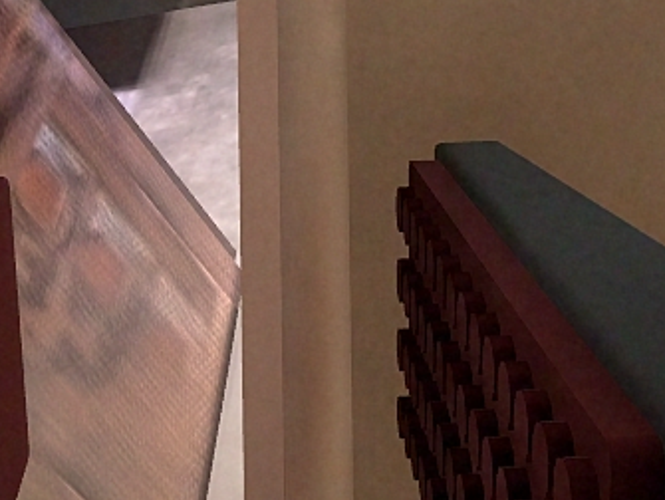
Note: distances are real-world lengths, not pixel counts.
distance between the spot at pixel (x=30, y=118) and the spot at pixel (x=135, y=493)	75 mm
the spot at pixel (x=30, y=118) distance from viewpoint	292 mm
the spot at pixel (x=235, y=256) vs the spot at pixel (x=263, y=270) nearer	the spot at pixel (x=263, y=270)
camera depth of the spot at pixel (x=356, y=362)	156 mm
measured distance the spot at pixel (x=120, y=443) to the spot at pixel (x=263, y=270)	208 mm
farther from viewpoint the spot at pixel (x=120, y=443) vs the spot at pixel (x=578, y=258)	the spot at pixel (x=120, y=443)
